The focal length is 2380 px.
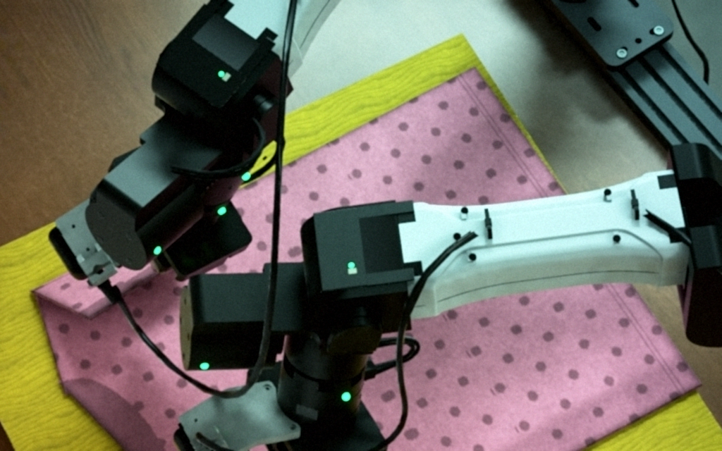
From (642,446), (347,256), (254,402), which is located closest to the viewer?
(347,256)

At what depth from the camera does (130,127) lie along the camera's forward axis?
6.663 feet

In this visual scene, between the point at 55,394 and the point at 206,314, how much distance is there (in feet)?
1.085

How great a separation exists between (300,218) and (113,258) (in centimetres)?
28.6

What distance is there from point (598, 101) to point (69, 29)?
465mm

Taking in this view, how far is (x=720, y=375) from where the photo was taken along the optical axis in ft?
6.227

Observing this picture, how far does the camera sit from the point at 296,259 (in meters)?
1.866

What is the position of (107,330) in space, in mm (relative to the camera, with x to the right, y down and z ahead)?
(-196, 82, 1843)

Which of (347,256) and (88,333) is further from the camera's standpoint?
(88,333)

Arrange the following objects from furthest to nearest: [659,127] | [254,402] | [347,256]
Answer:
1. [659,127]
2. [254,402]
3. [347,256]

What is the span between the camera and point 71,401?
1.821 metres

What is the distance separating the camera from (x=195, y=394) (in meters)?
1.814

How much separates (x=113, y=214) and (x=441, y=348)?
34.4cm

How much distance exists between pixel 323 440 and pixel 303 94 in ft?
1.613

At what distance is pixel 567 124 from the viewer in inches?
79.32

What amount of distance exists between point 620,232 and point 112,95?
26.55 inches

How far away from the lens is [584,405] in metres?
1.797

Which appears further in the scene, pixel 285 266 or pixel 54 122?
pixel 54 122

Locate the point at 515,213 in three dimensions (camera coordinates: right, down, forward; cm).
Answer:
(9.8, -0.8, 151.2)

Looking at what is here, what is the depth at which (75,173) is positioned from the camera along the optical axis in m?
2.011

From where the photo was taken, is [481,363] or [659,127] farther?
[659,127]

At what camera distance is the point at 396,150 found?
75.18 inches

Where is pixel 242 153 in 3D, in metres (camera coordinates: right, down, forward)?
(-0.079, -0.048, 1.591)
